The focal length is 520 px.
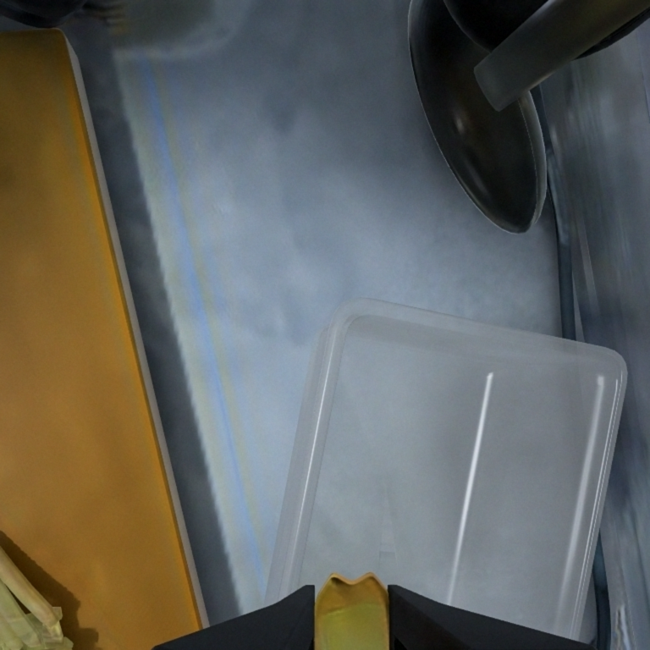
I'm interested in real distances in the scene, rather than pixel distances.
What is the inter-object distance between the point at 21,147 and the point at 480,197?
18.1cm

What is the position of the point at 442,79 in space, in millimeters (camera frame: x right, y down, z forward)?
(46, -96, 204)

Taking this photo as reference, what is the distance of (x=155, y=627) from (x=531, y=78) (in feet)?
0.792

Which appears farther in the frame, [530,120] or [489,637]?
[530,120]

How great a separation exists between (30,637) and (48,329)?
0.115 meters

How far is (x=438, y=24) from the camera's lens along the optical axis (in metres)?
0.191

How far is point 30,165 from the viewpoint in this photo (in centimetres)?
20.0

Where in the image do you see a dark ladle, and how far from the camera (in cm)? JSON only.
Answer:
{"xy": [493, 164], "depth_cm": 21.1}

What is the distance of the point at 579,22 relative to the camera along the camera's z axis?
0.120m

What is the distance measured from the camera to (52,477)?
8.09 inches

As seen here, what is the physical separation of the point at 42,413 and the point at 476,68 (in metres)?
0.198

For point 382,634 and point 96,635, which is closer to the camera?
point 382,634

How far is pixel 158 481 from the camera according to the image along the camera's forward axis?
215mm

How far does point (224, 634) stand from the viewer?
0.081m

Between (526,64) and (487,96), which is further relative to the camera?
(487,96)

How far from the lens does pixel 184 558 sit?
219mm

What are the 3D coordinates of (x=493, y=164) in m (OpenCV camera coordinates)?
(0.068, -0.065, 0.211)

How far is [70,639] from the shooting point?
0.209 metres
